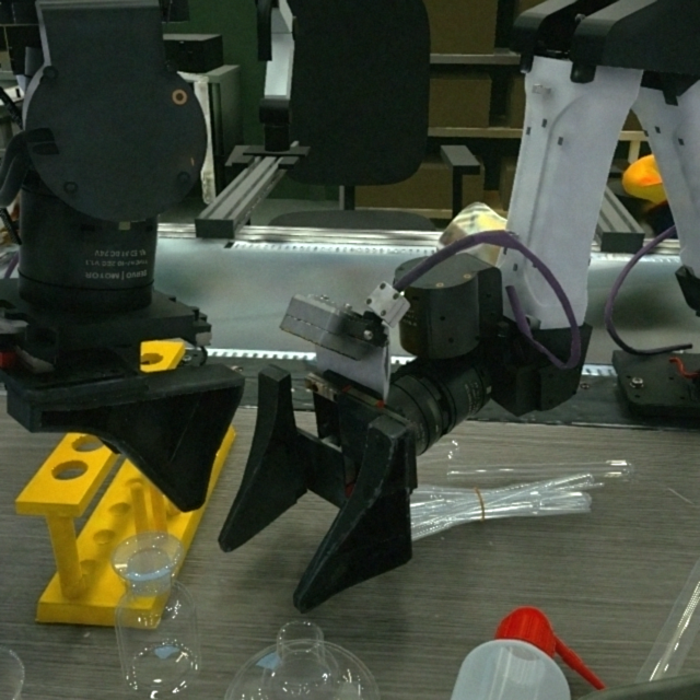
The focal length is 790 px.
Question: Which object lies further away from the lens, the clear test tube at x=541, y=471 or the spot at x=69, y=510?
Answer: clear test tube at x=541, y=471

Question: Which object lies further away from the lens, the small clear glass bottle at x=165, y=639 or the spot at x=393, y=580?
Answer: spot at x=393, y=580

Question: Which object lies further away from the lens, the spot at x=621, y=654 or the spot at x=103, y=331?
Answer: spot at x=621, y=654

